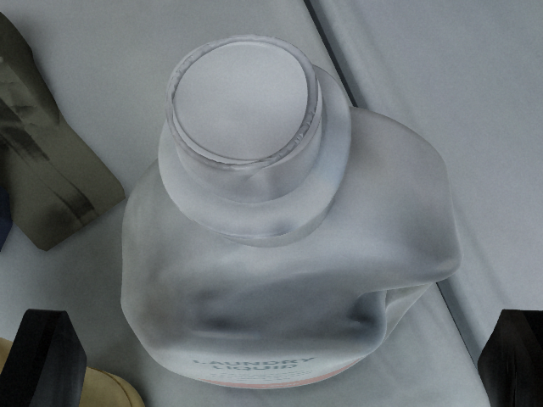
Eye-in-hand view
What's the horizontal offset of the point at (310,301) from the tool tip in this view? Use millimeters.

Roughly 13 mm to the right for the point at (310,301).

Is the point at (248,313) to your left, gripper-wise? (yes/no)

Yes

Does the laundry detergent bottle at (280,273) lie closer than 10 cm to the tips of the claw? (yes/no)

Yes

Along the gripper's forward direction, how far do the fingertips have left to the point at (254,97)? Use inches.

That'd be 2.1 in.

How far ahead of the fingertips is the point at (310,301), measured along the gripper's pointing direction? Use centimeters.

Something like 5.8 cm.

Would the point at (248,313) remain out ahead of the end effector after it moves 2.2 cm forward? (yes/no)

Yes

